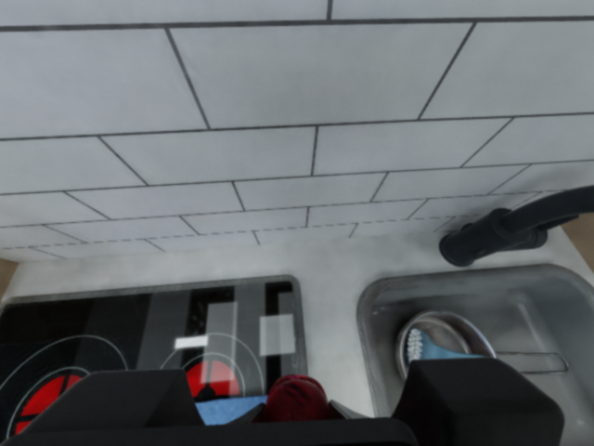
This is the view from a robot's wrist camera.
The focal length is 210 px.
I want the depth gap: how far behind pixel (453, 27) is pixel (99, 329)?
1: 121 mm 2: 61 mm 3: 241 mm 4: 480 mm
1
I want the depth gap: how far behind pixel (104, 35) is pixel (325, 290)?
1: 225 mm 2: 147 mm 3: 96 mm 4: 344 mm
2
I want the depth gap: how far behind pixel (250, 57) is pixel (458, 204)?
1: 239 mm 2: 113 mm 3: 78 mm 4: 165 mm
2
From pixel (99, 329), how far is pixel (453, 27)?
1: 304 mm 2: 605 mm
1
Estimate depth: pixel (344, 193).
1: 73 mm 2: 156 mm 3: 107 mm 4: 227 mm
2
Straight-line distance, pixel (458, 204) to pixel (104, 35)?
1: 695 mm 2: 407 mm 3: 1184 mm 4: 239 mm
4
